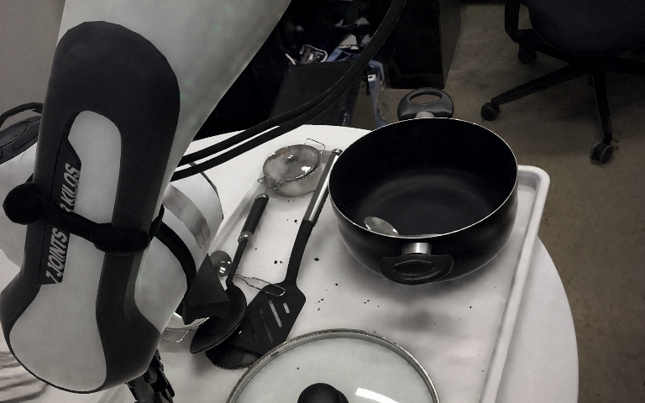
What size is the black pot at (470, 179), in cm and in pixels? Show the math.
Physical span ≈ 25.9 cm
Edges: (356, 259), (496, 134)
Span in pixels = √((496 − 356)² + (259 − 134)²) = 188 px
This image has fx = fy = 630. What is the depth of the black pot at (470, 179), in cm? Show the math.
Distance from the camera = focal length × physical span ÷ span in pixels = 630 × 25.9 ÷ 188 = 86.8 cm
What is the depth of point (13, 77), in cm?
158.3
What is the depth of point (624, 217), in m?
1.75
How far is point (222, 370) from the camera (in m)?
0.77
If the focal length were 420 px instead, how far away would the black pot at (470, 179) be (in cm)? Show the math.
Distance from the camera = focal length × physical span ÷ span in pixels = 420 × 25.9 ÷ 188 = 57.9 cm
